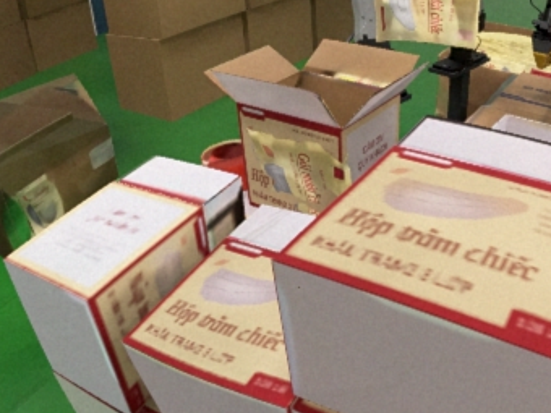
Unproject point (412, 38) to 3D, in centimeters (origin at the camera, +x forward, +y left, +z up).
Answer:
(92.2, -23.8, 30.1)

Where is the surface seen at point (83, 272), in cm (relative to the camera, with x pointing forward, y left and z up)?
(60.6, 22.3, -7.4)

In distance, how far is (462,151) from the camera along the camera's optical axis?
19.04 inches

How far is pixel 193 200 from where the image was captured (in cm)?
71.6

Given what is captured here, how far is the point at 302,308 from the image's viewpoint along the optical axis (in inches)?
15.18

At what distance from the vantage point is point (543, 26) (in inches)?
42.38

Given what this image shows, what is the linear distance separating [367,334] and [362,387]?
6.9cm

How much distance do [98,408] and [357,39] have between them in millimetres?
864

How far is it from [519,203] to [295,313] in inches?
7.72

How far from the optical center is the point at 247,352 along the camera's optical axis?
527 mm

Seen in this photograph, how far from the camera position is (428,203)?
0.41 meters

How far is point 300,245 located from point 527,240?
0.535 feet

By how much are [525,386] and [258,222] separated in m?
0.47

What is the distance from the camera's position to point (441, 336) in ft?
1.04

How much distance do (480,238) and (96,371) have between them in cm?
51.2

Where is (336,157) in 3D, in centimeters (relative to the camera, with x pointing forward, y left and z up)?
(79.9, -8.9, 7.1)

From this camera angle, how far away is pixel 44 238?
67.7 cm

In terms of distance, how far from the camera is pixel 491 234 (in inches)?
14.67
